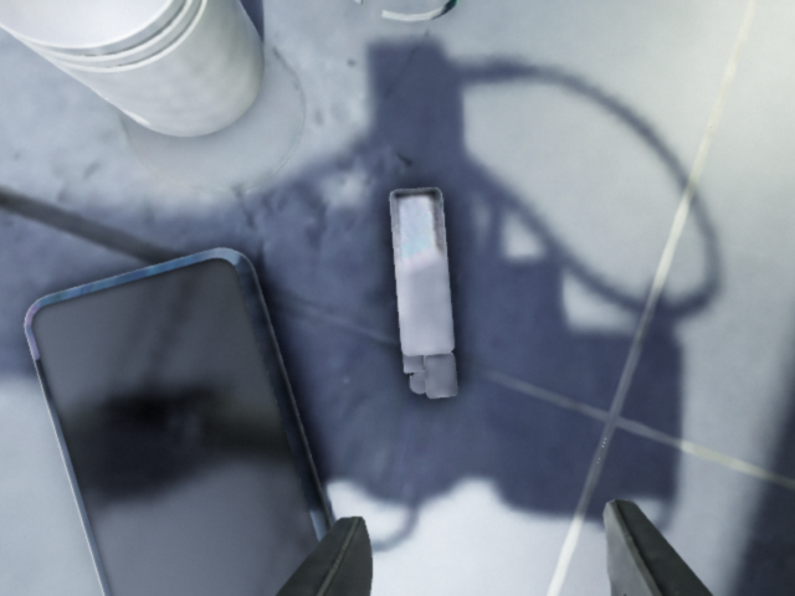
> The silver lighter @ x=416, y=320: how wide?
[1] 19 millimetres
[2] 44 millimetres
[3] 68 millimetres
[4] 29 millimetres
[1]
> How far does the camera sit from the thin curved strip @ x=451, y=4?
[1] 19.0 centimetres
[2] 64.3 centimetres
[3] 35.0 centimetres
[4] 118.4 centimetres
[1]
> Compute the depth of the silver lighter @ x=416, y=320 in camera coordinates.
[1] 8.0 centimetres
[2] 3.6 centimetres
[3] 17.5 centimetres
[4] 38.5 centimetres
[3]
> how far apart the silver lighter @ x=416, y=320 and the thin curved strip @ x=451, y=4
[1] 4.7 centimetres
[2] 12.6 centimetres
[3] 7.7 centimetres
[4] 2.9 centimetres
[2]
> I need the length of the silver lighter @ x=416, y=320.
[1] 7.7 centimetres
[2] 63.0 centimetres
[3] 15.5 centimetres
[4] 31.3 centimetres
[1]
